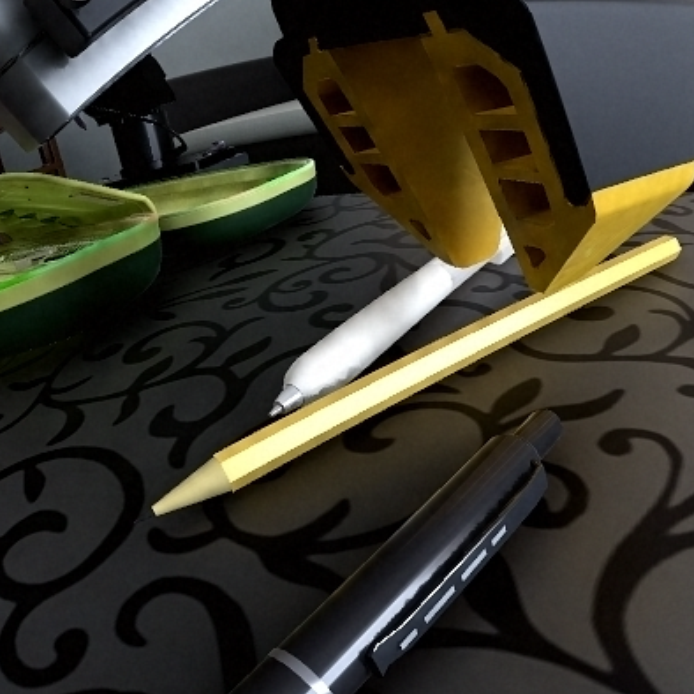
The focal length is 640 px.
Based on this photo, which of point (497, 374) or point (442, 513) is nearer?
point (442, 513)

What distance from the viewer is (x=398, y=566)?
0.08m

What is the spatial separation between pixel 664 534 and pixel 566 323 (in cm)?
7.9

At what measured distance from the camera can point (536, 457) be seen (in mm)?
97

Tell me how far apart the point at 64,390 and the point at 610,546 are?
17.0cm

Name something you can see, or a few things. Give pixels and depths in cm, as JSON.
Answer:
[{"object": "yellow pencil", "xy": [273, 439], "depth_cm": 12.3}, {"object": "green pencil case", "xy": [95, 273], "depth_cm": 22.2}]

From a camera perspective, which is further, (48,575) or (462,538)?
(48,575)

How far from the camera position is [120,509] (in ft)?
0.41

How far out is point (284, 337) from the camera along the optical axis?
18.6 cm

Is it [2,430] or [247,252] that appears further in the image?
[247,252]

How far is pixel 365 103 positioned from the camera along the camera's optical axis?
0.13 metres

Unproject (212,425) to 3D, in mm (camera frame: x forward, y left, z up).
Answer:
(149, 32, -18)

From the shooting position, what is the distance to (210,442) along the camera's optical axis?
0.14 meters

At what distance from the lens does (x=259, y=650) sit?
85 millimetres

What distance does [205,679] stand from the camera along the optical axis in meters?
0.08

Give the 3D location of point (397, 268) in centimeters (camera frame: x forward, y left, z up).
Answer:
(21.9, -1.7, 2.7)

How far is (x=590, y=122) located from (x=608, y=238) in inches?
1.27

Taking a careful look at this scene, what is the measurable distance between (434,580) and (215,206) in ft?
0.77
